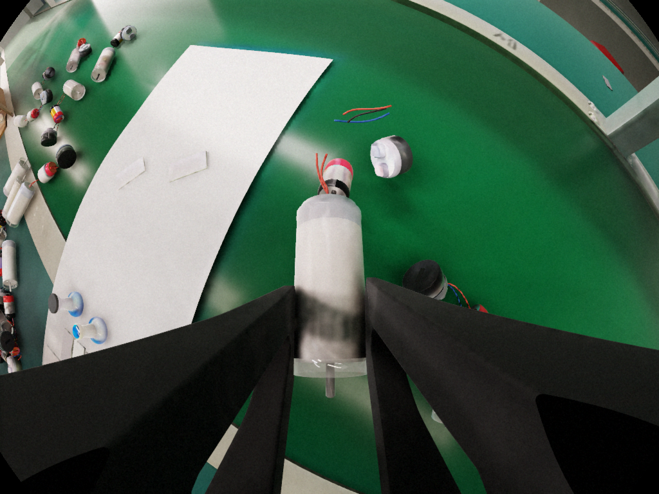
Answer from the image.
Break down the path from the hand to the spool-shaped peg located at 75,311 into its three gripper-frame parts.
188 millimetres left, 51 millimetres down, 41 millimetres forward.
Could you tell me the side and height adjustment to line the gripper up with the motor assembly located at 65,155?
249 millimetres left, 65 millimetres up.
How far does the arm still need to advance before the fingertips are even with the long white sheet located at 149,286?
60 millimetres.
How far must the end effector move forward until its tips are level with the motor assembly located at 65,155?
113 millimetres.
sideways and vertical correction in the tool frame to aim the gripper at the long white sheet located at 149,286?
113 millimetres left, 34 millimetres down.
